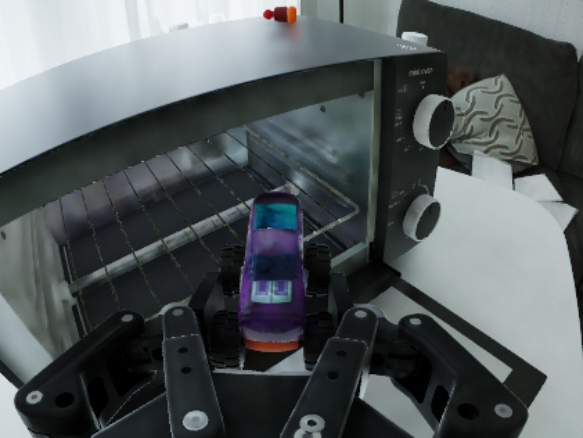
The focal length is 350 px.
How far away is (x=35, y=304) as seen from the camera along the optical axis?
17.4 centimetres

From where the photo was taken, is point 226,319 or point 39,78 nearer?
point 226,319

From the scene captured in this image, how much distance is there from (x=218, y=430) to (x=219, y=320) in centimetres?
7.3

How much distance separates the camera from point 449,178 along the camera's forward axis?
1.524 ft

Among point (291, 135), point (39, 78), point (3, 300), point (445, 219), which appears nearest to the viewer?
point (3, 300)

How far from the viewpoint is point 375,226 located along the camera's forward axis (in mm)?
291

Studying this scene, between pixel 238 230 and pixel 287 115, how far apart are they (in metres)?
0.121

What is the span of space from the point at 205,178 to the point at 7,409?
33.0 cm

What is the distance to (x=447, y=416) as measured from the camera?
69 mm

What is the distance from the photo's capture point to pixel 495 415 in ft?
0.217

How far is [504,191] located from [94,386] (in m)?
0.520

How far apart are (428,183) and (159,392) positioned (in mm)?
275

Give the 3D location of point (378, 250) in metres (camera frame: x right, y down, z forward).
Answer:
(0.077, 0.027, 0.302)

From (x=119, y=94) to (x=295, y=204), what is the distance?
105 mm

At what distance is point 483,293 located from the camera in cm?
31.0

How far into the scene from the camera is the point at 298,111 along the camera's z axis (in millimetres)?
304

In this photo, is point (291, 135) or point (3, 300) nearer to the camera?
point (3, 300)

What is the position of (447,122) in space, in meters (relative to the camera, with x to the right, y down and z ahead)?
(0.117, -0.074, 0.241)

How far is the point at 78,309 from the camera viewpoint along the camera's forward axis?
0.266 metres

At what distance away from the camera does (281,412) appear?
7.6 cm

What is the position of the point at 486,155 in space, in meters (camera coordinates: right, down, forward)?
(0.683, -0.229, 1.092)

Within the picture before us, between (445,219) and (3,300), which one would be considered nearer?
(3,300)

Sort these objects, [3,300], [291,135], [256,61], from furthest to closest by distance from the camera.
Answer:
1. [291,135]
2. [256,61]
3. [3,300]
